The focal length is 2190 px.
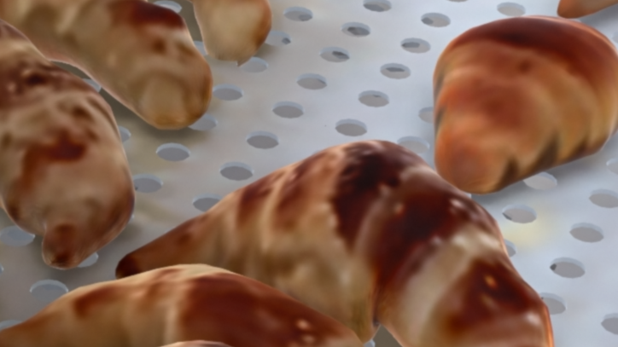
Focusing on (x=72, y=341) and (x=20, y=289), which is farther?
(x=20, y=289)

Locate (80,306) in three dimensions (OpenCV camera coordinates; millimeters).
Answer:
(-47, 27, 449)

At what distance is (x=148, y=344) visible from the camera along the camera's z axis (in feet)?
1.446

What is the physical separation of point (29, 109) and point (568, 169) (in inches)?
5.46

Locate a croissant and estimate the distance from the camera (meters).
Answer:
(495, 101), 0.530 meters

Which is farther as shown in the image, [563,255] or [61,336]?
[563,255]

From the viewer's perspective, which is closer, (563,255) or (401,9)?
(563,255)

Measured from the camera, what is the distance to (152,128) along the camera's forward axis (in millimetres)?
544

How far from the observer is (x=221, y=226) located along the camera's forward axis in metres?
0.475

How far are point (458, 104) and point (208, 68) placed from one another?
62 mm

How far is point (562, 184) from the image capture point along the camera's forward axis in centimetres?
53.9

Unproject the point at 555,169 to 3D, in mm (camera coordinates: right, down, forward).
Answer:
(61, -1, 545)

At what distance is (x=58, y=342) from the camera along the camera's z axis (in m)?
0.448

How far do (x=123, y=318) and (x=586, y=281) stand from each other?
0.388 ft

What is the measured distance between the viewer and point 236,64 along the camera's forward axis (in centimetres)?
57.6

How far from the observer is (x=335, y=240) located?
0.451 meters

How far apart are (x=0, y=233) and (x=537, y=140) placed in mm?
130

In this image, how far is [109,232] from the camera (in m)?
0.489
